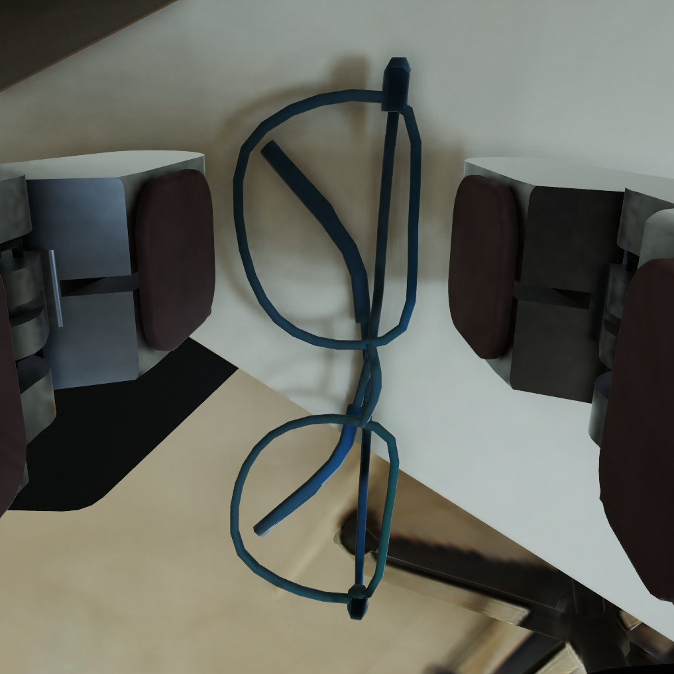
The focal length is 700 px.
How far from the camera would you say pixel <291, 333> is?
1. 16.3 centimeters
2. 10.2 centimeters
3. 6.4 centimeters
1. 16.3 centimeters
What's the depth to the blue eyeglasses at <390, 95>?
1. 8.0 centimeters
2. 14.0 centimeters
2. 14.0 centimeters
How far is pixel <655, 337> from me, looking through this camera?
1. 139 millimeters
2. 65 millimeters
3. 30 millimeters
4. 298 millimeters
2. 65 millimeters
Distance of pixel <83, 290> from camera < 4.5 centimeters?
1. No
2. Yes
1. No
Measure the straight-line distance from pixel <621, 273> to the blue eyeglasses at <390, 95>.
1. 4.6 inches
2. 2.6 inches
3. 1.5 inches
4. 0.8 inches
2. 2.6 inches
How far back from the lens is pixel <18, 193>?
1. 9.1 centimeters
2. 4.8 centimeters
1. 9.1 centimeters
